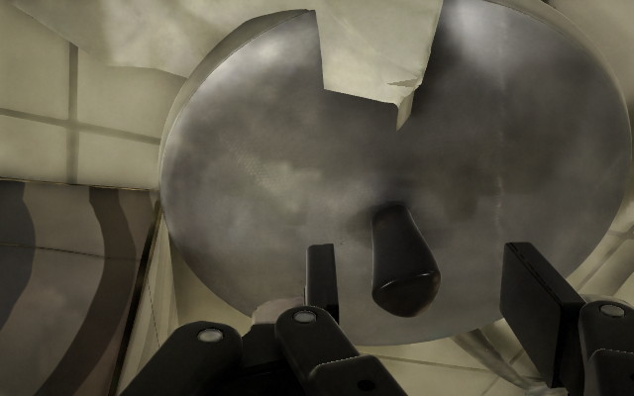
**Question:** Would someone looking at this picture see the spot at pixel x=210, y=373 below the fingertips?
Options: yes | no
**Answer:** yes

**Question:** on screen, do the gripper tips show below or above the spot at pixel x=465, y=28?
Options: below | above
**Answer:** below

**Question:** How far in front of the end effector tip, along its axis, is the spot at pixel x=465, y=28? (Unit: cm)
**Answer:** 1.2 cm

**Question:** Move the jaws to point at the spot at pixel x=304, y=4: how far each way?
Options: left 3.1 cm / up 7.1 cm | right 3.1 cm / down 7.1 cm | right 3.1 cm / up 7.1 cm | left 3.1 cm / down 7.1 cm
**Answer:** left 3.1 cm / up 7.1 cm

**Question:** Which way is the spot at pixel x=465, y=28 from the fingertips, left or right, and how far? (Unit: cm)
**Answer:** right 1.1 cm

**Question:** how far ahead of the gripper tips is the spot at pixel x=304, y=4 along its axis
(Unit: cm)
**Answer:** 1.2 cm

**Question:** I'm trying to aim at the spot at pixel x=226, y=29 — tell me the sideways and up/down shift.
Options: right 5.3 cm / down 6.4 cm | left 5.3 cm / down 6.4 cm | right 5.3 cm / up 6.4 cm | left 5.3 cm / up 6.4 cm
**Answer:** left 5.3 cm / up 6.4 cm

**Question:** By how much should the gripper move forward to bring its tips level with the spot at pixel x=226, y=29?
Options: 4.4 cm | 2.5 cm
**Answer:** 2.5 cm

